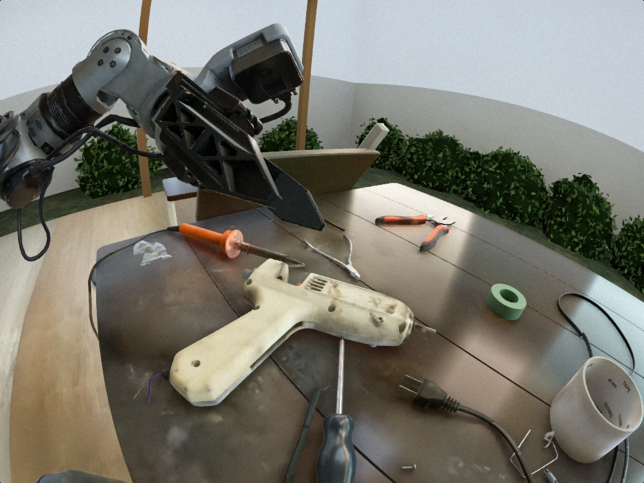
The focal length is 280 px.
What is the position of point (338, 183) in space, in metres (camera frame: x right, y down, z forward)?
(0.036, -0.126, 0.593)

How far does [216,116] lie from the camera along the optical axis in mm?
110

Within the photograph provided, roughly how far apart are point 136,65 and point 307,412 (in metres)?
0.296

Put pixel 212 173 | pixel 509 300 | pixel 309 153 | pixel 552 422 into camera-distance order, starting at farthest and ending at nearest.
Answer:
pixel 309 153 > pixel 509 300 > pixel 552 422 > pixel 212 173

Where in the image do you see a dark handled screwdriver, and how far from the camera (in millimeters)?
[337, 458], 125 millimeters

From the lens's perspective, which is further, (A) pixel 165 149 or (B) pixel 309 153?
(B) pixel 309 153

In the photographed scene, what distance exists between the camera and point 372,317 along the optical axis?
0.221 metres

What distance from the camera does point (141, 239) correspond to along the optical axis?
0.352 m

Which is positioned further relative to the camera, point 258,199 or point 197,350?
point 197,350

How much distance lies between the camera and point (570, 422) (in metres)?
0.122

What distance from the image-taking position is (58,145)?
0.504 ft

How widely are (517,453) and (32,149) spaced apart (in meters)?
0.464

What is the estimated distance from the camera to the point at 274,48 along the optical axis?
14.1 centimetres

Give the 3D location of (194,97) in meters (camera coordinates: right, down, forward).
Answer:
(-0.063, -0.072, 0.115)

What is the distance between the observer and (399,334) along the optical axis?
217 mm

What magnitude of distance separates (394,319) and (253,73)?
21.1 cm

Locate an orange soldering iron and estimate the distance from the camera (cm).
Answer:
(224, 241), 33.3 cm

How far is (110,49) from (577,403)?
0.466 meters

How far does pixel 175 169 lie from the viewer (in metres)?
0.152

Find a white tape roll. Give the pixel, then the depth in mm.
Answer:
(578, 395), 127 mm
